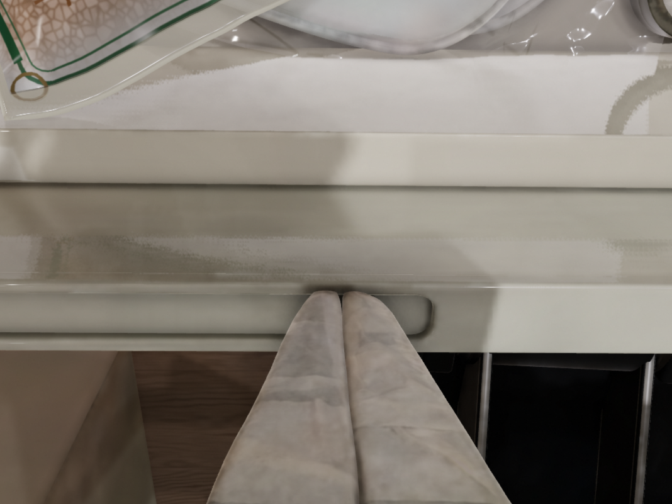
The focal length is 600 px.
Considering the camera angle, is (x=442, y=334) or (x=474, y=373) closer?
(x=442, y=334)

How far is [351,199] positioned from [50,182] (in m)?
0.09

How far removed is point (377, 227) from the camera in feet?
0.50

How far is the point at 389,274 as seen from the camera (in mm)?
130

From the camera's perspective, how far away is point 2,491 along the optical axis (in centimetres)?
56.7

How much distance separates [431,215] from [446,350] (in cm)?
4.0

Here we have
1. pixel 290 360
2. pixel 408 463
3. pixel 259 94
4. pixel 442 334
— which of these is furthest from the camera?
pixel 259 94

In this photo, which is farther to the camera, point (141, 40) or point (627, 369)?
point (627, 369)

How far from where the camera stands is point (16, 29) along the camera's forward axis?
174mm

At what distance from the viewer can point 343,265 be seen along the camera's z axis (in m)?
0.13

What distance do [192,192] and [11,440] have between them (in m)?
0.59

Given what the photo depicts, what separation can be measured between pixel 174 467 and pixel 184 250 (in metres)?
0.89

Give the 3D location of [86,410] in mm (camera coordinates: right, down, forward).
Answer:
(-281, 178, 666)

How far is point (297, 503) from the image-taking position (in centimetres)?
6.5

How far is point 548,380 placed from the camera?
2.033ft

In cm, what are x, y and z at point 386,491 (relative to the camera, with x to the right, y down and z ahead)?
(0.6, 2.7, 6.7)

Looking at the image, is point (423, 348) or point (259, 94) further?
point (259, 94)

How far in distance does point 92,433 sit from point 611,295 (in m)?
0.67

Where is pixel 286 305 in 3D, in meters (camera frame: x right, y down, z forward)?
(-0.011, 0.012, 0.131)

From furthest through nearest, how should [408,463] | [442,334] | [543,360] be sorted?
[543,360]
[442,334]
[408,463]

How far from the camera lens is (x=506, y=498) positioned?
0.220 feet

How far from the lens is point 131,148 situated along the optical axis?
0.550 ft

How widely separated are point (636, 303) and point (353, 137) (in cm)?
8.3
